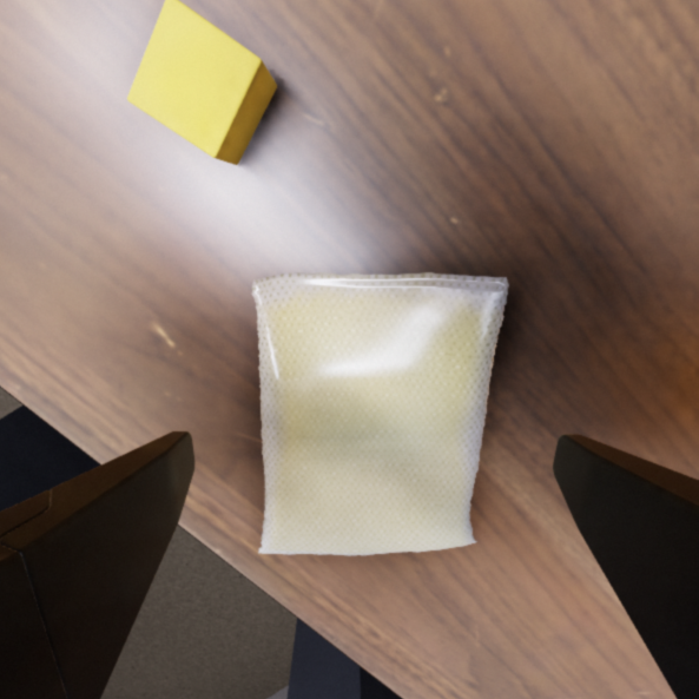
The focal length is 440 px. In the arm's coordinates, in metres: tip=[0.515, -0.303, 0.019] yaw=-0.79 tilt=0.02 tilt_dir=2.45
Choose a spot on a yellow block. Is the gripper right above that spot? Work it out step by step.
Yellow block: pixel (191, 103)
Spot straight below the gripper: (365, 388)
Offset right in the picture ≈ -0.044 m
Offset up in the picture ≈ 0.079 m
Picture right, in the arm's axes = (cos(yaw), sin(yaw)) = (cos(-0.79), sin(-0.79)) = (0.704, -0.710)
Picture up, in the arm's axes = (-sin(yaw), cos(yaw)) = (0.710, 0.704)
Move = offset right × picture right + offset up × picture up = -0.044 × (0.704, -0.710) + 0.079 × (0.710, 0.704) = (0.025, 0.087) m
New position = tip + move = (0.515, -0.303) + (0.025, 0.087) = (0.540, -0.216) m
Distance to move = √(0.025² + 0.087²) = 0.091 m
Lined up (within 0.02 m)? 0.091 ≥ 0.02, so no
